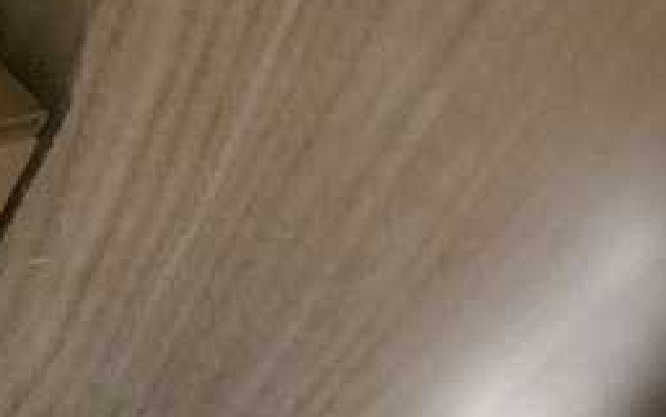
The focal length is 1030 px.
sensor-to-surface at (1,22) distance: 195 millimetres.
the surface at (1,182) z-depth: 190 millimetres.
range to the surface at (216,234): 185 millimetres.
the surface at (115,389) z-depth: 205 millimetres.
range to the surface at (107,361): 204 millimetres.
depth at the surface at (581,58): 147 millimetres.
